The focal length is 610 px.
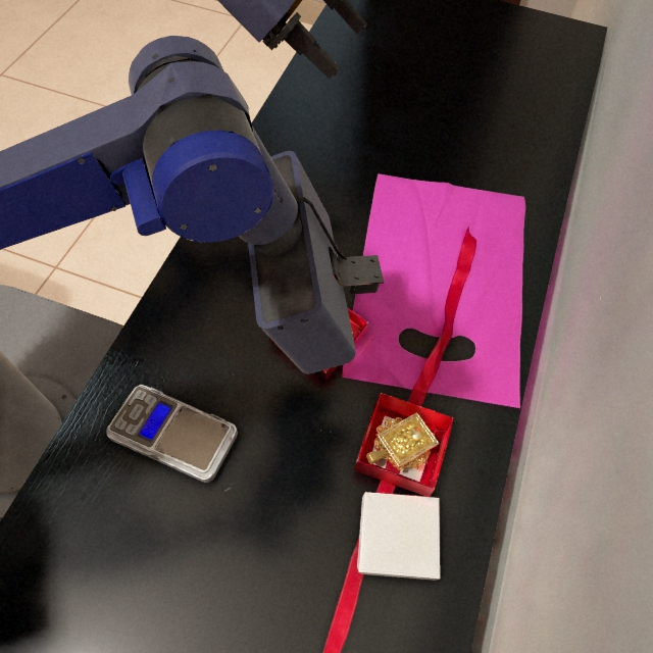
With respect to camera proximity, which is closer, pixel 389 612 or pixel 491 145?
pixel 389 612

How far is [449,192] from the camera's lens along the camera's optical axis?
800 mm

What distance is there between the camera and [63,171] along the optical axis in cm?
28.6

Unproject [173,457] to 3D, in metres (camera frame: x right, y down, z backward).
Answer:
(-0.146, 0.126, -0.589)

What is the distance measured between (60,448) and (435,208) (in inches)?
20.32

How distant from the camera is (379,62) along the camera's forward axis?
938mm

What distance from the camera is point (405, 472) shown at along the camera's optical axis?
1.984ft

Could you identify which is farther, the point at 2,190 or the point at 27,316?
the point at 27,316

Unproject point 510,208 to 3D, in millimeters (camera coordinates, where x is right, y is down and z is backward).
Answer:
(237, -152, -791)

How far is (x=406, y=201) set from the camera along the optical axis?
31.11 inches

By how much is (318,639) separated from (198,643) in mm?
103

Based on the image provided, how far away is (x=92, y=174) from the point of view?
293mm

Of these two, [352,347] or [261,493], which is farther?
[261,493]

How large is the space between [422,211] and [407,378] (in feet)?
0.78

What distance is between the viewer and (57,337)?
45.11 inches

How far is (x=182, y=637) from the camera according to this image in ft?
1.72

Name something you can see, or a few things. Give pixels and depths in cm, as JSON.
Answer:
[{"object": "red ribbon", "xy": [334, 635], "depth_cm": 52.7}, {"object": "gold pendant", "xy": [405, 440], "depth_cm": 60.1}, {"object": "pink bag", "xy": [436, 228], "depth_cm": 76.9}, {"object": "silver digital scale", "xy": [180, 436], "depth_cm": 59.9}, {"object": "white square box", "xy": [413, 538], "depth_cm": 56.4}]

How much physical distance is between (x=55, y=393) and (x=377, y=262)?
2.598 feet
